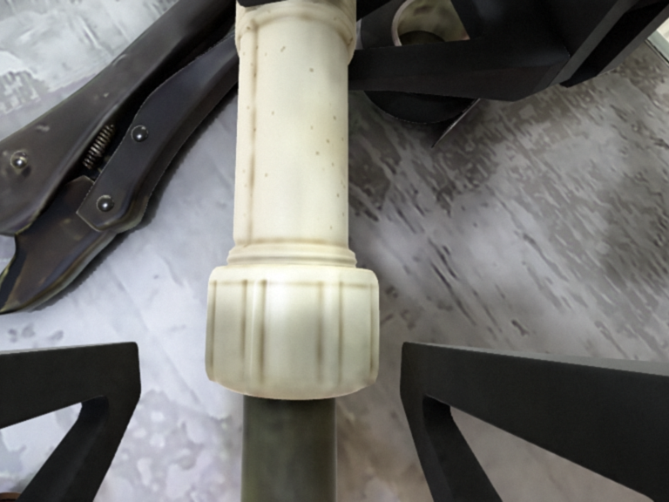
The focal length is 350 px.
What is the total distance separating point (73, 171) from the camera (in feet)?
0.42

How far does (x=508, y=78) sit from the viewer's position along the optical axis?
0.345 feet

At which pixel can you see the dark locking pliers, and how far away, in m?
[184,67], 0.137 m

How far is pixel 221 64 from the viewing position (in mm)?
138

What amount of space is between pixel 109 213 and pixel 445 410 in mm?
129

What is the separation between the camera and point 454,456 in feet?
0.22

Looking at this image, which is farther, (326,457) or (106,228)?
(106,228)

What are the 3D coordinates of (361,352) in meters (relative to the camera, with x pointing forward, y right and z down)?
(0.070, 0.005, 0.020)

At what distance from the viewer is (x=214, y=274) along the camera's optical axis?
7.2cm

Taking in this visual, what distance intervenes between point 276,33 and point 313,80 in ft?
0.04

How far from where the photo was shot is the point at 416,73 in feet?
0.34

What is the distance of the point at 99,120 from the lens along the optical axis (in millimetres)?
129

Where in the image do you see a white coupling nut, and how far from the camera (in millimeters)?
(317, 331), 64 millimeters

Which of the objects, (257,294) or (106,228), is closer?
(257,294)

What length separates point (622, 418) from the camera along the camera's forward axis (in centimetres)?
3.3

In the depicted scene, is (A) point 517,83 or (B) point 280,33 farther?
(A) point 517,83

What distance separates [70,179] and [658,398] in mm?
170

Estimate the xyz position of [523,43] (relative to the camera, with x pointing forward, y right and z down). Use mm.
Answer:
(101, 50, -56)

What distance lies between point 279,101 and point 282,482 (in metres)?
0.08
